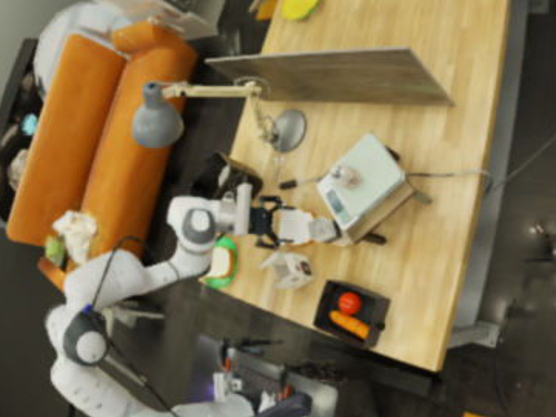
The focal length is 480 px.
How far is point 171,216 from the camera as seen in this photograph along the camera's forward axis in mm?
1220

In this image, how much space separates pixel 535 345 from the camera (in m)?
1.519

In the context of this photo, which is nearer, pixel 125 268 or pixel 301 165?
pixel 125 268

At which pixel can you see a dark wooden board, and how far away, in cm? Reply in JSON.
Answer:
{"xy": [325, 79], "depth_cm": 126.4}

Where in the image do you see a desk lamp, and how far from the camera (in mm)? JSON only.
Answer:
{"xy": [157, 120], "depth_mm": 1265}

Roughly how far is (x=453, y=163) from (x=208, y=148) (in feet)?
6.751

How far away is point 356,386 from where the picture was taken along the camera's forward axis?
197.9 centimetres

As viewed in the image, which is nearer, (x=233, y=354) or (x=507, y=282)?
(x=233, y=354)

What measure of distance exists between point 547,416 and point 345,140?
1.232m

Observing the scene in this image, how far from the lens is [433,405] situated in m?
1.732

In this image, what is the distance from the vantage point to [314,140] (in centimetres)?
145.1

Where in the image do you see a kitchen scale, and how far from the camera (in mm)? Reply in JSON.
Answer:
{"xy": [382, 179], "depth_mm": 1066}

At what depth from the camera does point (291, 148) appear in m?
1.497

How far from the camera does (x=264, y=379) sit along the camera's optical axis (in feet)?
4.535

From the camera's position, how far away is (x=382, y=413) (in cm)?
187.0

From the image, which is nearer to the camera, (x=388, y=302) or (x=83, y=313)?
(x=83, y=313)

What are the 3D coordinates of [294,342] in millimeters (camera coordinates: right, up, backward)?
(70, -644, -2243)

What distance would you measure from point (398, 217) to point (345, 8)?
0.750 m

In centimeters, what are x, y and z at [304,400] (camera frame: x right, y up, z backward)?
(3.6, -32.2, -75.8)

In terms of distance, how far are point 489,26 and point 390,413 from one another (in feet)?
5.051

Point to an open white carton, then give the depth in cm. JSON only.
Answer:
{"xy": [299, 265], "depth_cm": 132.6}
